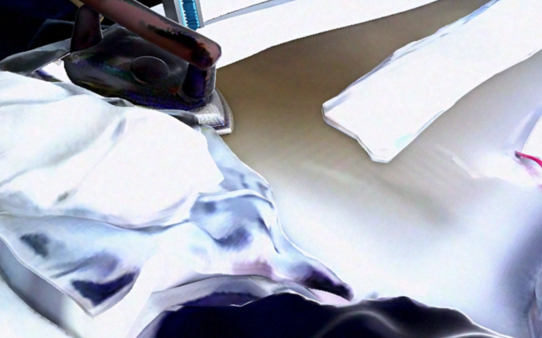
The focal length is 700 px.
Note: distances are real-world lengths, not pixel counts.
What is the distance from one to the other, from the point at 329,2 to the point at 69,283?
65.8cm

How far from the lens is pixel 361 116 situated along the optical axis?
78.2 cm

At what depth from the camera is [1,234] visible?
531mm

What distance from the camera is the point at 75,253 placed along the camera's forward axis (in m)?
0.528

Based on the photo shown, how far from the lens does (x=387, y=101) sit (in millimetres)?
817

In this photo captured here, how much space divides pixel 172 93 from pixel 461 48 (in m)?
0.453

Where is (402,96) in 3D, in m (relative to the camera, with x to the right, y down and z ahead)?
(0.157, -0.087, 0.831)

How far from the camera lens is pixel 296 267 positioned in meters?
0.583

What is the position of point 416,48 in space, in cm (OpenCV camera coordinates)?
(19.6, -16.2, 93.9)

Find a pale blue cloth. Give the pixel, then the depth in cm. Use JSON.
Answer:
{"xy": [243, 225], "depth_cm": 58.0}

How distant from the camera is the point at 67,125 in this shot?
2.037 feet

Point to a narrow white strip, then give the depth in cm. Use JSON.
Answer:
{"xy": [539, 147], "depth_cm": 81.0}

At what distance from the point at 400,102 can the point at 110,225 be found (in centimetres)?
40.6

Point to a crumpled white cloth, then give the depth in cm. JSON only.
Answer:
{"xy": [34, 167], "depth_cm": 58.3}

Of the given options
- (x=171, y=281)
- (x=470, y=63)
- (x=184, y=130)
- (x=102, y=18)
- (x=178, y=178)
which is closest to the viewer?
(x=171, y=281)

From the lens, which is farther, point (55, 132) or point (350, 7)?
point (350, 7)

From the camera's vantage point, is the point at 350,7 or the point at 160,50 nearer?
the point at 160,50

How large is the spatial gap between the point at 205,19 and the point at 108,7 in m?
0.242

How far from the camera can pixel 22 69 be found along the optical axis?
0.747 meters

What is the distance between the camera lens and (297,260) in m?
0.589
